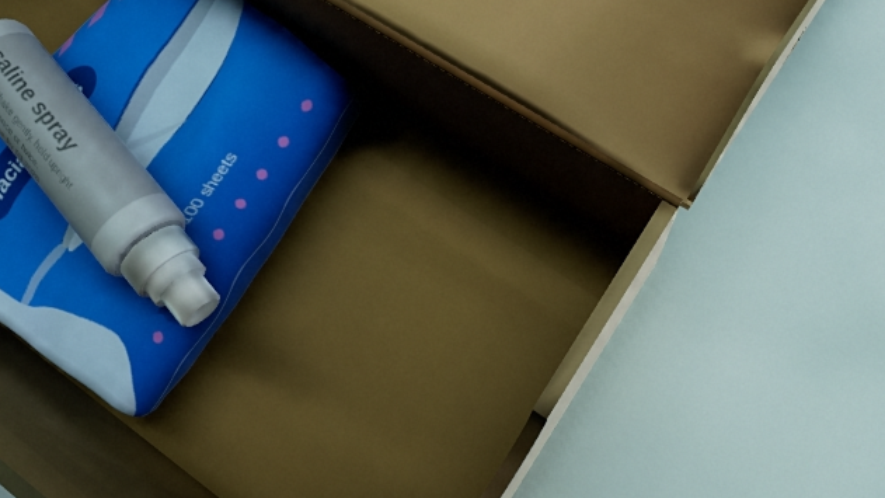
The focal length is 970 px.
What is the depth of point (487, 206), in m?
0.328
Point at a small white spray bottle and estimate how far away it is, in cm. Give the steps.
Pixel: (103, 218)
Endpoints: (53, 203), (124, 144)
Span in the image = √((124 - 53)² + (203 - 144)²) = 92 px
True span ≈ 2.7 cm
Depth = focal length × true span / span in the image = 970 × 2.7 / 92 = 28.5 cm
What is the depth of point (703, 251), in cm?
31.6
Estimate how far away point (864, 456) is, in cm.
29.3
